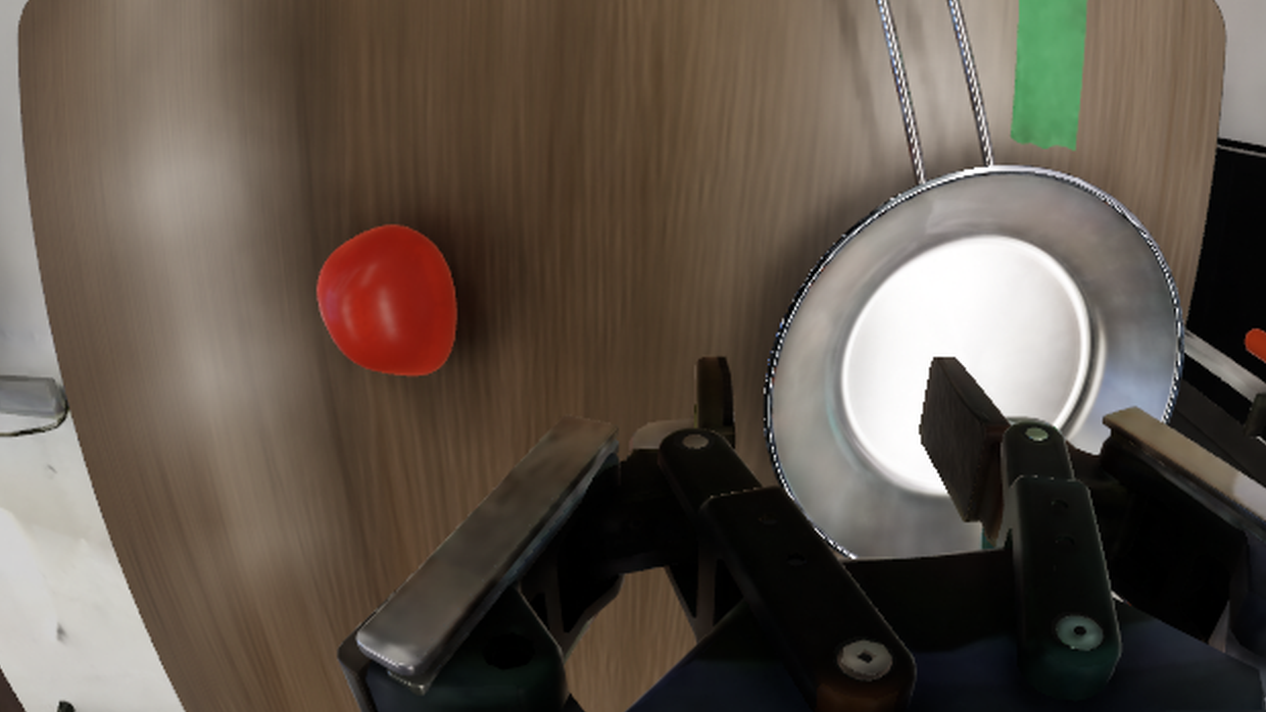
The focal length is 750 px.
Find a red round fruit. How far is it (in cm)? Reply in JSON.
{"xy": [397, 296], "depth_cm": 19.5}
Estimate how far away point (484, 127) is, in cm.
21.4
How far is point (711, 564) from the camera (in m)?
0.099
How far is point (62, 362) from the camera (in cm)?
25.2
